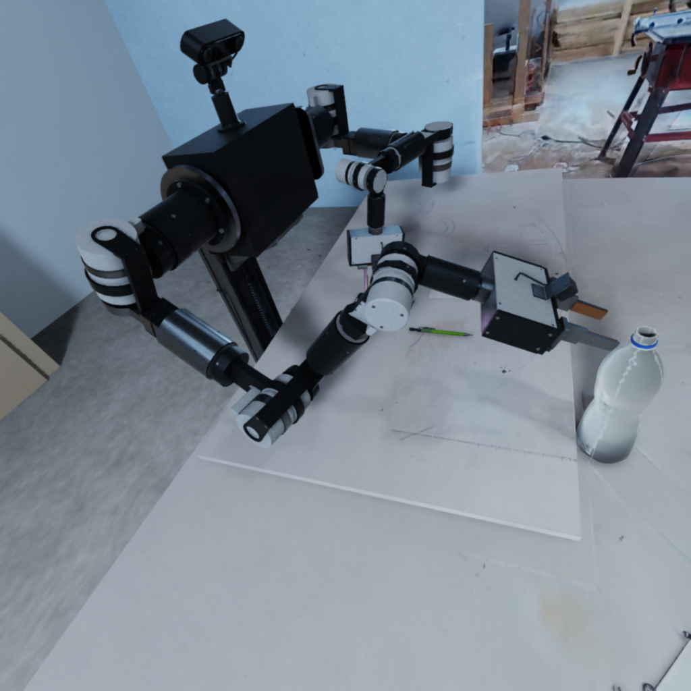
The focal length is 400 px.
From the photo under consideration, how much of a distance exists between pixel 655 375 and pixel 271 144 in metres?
0.910

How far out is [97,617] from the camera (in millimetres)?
698

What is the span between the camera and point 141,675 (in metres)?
0.620

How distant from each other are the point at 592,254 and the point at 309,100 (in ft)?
3.154

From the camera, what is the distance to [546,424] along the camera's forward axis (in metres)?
0.748

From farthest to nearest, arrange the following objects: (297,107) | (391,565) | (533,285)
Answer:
(297,107)
(391,565)
(533,285)

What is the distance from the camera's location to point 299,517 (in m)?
0.751

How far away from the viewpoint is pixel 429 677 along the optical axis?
54.6 centimetres

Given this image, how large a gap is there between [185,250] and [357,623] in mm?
745

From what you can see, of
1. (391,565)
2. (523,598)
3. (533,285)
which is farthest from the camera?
(391,565)

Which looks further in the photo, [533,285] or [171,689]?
[171,689]

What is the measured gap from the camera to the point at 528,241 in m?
1.194

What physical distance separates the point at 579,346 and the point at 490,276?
48.8 centimetres

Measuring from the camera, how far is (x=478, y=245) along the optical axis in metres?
1.235

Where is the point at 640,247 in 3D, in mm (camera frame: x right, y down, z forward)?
(818, -271, 1111)

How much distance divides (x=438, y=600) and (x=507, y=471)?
9.36 inches

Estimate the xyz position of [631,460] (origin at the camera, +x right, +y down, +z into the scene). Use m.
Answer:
(0.500, 0.201, 0.699)

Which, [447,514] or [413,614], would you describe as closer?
[413,614]

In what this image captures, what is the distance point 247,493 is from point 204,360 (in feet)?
0.961

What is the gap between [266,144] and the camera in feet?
3.140

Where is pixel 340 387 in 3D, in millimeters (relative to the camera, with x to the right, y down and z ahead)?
(-12, 98, 926)

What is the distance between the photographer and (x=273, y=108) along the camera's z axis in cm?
102.1
